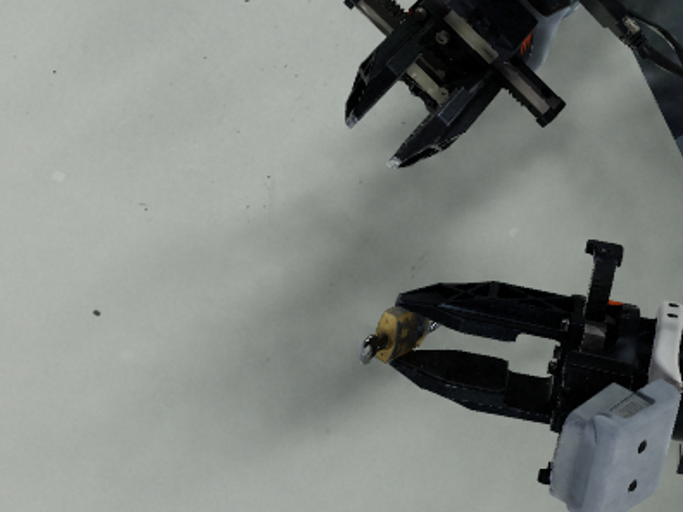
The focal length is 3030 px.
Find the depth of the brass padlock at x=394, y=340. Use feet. 4.2 ft
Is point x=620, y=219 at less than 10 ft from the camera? yes
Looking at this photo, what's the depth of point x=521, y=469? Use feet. 4.6 ft
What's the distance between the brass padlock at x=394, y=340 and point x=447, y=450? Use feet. 0.4 ft
